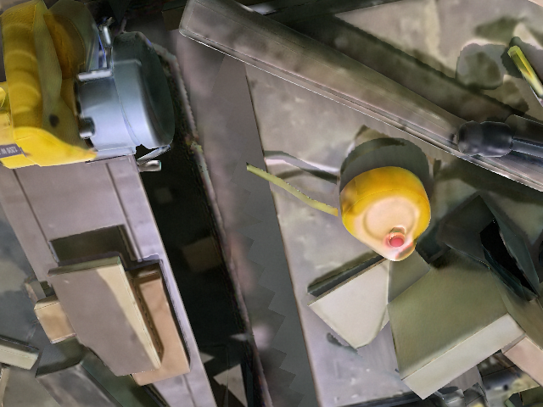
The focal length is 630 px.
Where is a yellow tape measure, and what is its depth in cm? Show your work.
Position in the image: (381, 203)
Endpoints: (348, 182), (423, 231)
Size in pixels = √((423 − 348)² + (231 − 182)²) = 90 px
Physical size ≈ 6.2 cm
Distance = focal length × physical size / size in pixels = 630 × 6.2 / 90 = 43.4 cm
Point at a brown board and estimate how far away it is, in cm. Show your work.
Position in the image: (100, 313)
Endpoints: (74, 330), (138, 305)
Size in pixels = √((138 − 74)² + (330 − 305)²) = 69 px
Physical size ≈ 9.4 cm
Distance = focal length × physical size / size in pixels = 630 × 9.4 / 69 = 85.8 cm
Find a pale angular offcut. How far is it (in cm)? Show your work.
Position in the image: (367, 297)
Endpoints: (330, 327), (430, 268)
Size in pixels = √((430 − 330)² + (327 − 268)²) = 116 px
Physical size ≈ 9.1 cm
Distance = focal length × physical size / size in pixels = 630 × 9.1 / 116 = 49.4 cm
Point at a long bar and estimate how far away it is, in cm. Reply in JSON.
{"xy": [283, 44], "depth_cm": 36.9}
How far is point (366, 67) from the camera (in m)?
0.393
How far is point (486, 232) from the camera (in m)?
0.464
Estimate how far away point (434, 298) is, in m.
0.450
